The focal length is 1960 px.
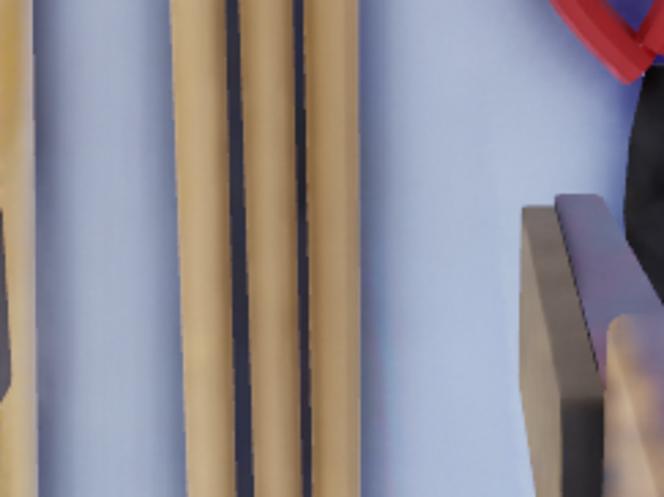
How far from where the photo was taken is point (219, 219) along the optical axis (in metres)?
0.309

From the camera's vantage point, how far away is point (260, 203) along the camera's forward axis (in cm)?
30.7

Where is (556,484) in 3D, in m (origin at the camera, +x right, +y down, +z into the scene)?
(0.016, 0.016, 0.136)

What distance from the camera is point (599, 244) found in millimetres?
163

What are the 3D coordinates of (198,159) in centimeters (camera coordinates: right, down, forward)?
(-2.1, -1.4, 30.5)

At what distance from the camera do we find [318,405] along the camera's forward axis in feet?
1.045

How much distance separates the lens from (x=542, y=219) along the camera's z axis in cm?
17.2

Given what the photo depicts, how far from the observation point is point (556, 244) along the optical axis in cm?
16.5

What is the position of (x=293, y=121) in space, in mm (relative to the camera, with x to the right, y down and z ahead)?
(-6, -20, 306)

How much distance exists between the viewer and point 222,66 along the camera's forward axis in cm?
30.3

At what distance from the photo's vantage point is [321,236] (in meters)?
0.309

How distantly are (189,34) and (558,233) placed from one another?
0.461ft

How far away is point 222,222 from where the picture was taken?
0.310 m
